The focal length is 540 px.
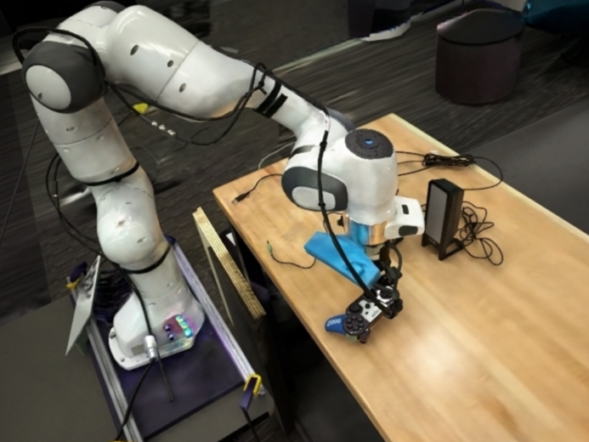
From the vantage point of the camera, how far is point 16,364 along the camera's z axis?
1.248 meters

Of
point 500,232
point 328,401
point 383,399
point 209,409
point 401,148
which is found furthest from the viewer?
point 328,401

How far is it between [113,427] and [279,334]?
31.94 inches

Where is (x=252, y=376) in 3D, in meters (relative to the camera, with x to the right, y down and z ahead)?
(-0.083, 0.310, 1.062)

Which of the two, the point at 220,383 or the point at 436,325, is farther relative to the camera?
the point at 220,383

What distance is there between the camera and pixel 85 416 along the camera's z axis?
3.651 ft

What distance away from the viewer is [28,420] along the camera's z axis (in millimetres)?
1124

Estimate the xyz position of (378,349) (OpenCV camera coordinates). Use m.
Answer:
(0.155, 0.237, 0.988)

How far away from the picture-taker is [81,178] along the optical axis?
925mm

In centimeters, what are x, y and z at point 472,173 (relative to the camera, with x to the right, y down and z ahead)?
(44.0, -11.7, 133.7)

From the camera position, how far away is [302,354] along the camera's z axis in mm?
2037

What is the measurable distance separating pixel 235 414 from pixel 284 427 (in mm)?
881

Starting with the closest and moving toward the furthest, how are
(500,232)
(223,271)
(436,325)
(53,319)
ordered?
(436,325) → (500,232) → (53,319) → (223,271)

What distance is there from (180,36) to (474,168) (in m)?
0.872

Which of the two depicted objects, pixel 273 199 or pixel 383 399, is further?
pixel 273 199

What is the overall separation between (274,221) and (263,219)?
31mm

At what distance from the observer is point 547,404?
86.1 centimetres

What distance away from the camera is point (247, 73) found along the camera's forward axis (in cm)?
80.6

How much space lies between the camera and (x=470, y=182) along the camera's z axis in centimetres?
131.3

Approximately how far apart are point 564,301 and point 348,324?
15.97 inches

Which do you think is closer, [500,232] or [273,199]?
[500,232]

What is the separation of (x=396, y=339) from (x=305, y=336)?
942 millimetres

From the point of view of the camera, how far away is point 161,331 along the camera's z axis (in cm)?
115.5
